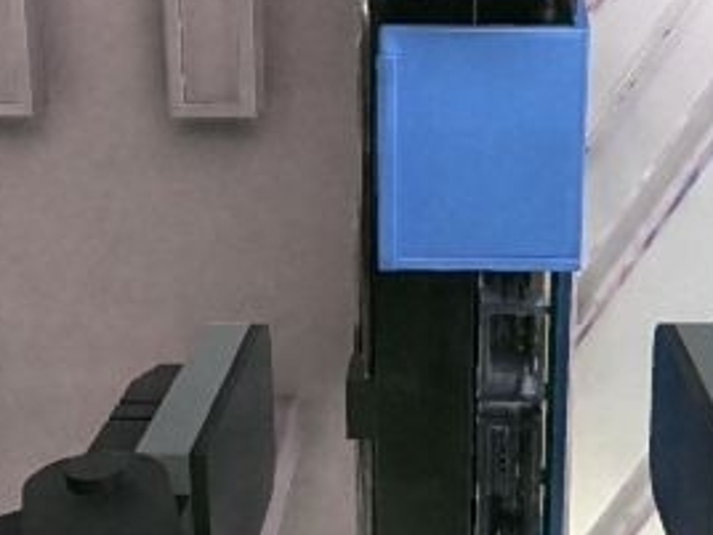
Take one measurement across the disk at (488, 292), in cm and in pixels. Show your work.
True size ≈ 2.6 cm
Opposite edges: (354, 290), (571, 294)
Apparent size = √((571 − 354)² + (294 − 290)²) = 217 px
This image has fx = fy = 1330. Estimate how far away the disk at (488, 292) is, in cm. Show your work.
Distance = focal length × true size / apparent size = 1330 × 2.6 / 217 = 15.9 cm
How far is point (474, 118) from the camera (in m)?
0.142
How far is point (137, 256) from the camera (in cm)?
30.4
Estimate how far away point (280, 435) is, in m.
0.291
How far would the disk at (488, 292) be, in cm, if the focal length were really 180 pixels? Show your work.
Distance = focal length × true size / apparent size = 180 × 2.6 / 217 = 2.2 cm
